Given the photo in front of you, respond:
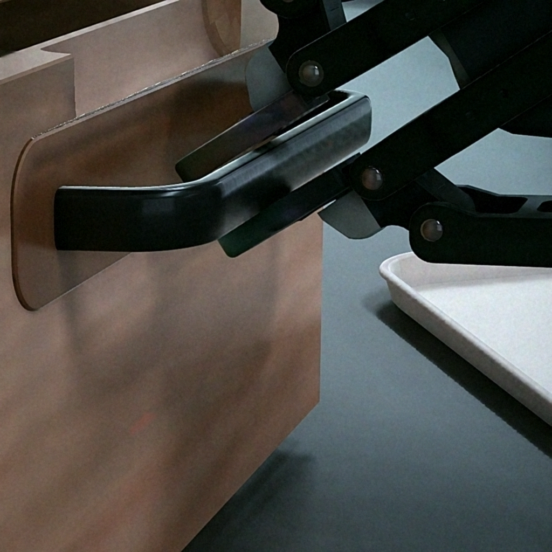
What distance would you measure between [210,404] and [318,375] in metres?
0.115

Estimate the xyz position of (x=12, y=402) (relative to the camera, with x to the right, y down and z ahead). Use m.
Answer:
(-0.058, 0.028, 0.446)

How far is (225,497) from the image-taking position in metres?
0.601

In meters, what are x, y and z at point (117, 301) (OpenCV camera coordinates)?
(-0.039, 0.006, 0.501)

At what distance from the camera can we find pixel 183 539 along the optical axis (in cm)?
56.7

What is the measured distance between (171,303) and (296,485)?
0.139 m

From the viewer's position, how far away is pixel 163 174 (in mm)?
522

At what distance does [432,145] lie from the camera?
0.476 meters

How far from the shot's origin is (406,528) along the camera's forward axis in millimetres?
622

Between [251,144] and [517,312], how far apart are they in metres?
0.378

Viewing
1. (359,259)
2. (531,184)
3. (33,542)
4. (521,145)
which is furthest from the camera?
(521,145)

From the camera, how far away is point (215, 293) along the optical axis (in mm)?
575

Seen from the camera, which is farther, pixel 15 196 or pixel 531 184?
pixel 531 184

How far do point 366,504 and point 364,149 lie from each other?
0.609 m

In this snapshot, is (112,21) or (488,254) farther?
(112,21)

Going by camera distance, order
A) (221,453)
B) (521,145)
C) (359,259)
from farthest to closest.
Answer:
(521,145) → (359,259) → (221,453)

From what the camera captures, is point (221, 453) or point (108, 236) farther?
point (221, 453)

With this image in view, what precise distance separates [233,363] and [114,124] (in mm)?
130

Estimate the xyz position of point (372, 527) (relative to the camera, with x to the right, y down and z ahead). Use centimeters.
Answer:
(3.0, 7.7, 62.3)

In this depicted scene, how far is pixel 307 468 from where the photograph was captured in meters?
0.676

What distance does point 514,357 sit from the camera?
2.585ft

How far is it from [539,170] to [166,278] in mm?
654

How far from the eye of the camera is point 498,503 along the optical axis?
0.641 m
